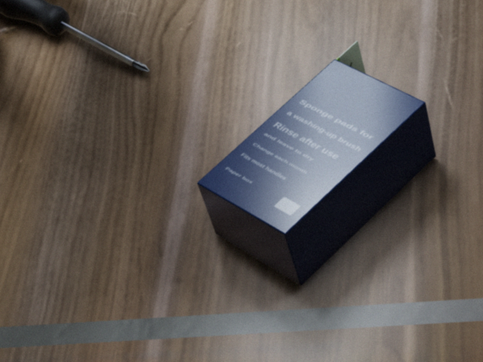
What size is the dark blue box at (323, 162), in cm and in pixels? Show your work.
Real size ~ 15.5 cm
Edges: (236, 246), (399, 90)
Size in pixels = sqrt((399 - 236)**2 + (246 - 90)**2) = 226 px
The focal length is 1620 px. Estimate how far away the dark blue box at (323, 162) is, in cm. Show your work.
Distance from the camera = focal length * real size / size in pixels = 1620 * 15.5 / 226 = 111.1 cm
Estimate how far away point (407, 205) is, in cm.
111.7
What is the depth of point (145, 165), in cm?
120.5
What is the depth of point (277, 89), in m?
1.226
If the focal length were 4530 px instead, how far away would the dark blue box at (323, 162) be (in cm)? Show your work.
Distance from the camera = focal length * real size / size in pixels = 4530 * 15.5 / 226 = 310.7 cm
